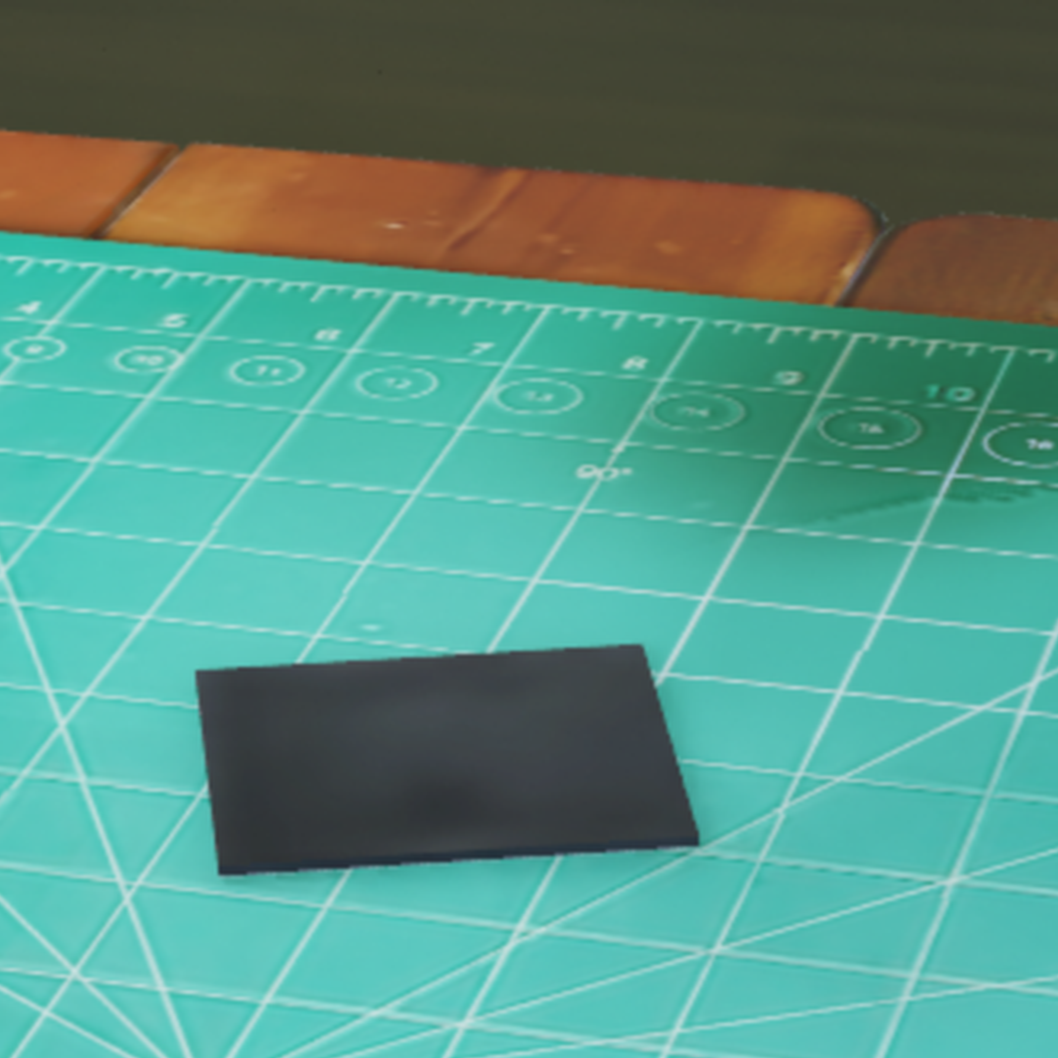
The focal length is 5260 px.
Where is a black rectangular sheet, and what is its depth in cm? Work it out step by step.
Pixel: (617, 787)
Edge pixels: (205, 773), (672, 744)
Apparent size = √((672 - 205)² + (773 - 744)²) = 468 px
Actual size ≈ 6.3 cm
Depth = focal length × actual size / apparent size = 5260 × 6.3 / 468 = 70.8 cm
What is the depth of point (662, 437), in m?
0.806
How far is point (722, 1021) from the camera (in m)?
0.646
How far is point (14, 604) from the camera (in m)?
0.756
